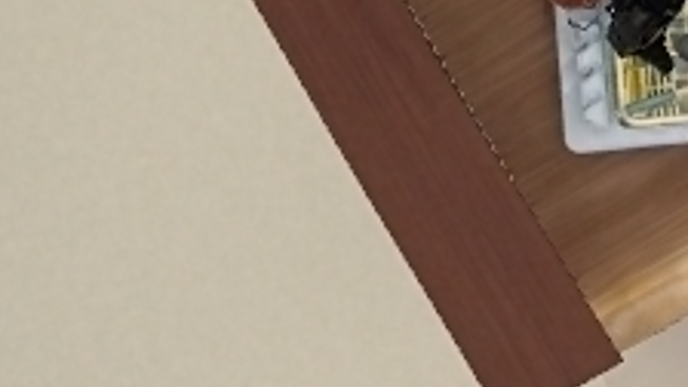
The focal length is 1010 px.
Give an estimate of the distance between pixel 661,13 and the yellow dish drainer near 637,81. I need it in cm. Reply in plain English.

I get 26.4 cm.

Please report the distance between the lens and the yellow dish drainer near 637,81. I need it in cm. Reply in plain English.

Its depth is about 112.8 cm.

What's the 3D distance pixel 668,133 to pixel 569,139? I need it in cm. Reply in plain English.

Just about 10.9 cm.

Depth estimate for pixel 661,13, please. I need it in cm. Reply in plain English.

87.1 cm, roughly.

Is the gap between the camera and pixel 637,93 smaller than 200 cm?

Yep

What's the distance from my viewpoint to pixel 612,93? I need it in cm. Reply in plain English.

Pixel 612,93 sits about 111.0 cm away.

